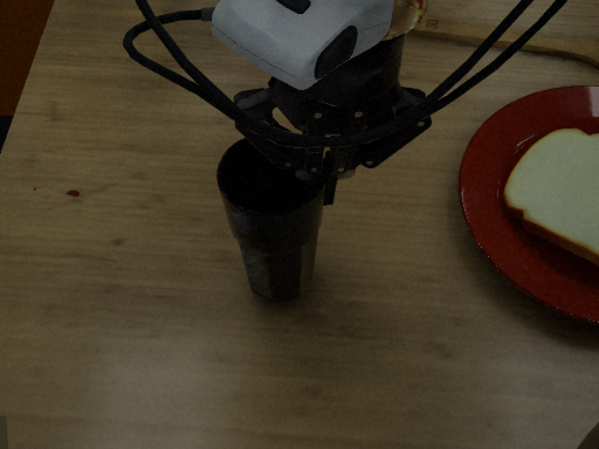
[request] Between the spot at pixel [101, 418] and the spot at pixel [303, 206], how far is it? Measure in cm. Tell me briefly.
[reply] Just about 22.3 cm.
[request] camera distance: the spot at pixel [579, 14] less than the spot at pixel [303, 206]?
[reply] nope
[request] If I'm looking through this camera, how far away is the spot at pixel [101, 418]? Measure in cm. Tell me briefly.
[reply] 70.6 cm, roughly.
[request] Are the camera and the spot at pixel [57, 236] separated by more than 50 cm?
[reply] yep
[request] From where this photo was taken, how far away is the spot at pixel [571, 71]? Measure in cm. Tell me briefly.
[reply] Roughly 91.9 cm.
